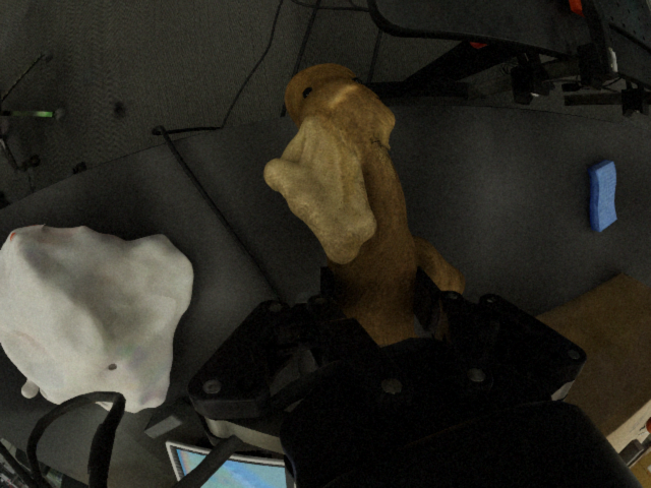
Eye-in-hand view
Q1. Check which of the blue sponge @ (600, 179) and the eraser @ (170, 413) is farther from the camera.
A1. eraser

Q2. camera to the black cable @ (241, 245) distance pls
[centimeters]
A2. 34.2

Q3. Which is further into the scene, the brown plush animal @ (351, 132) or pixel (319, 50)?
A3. pixel (319, 50)

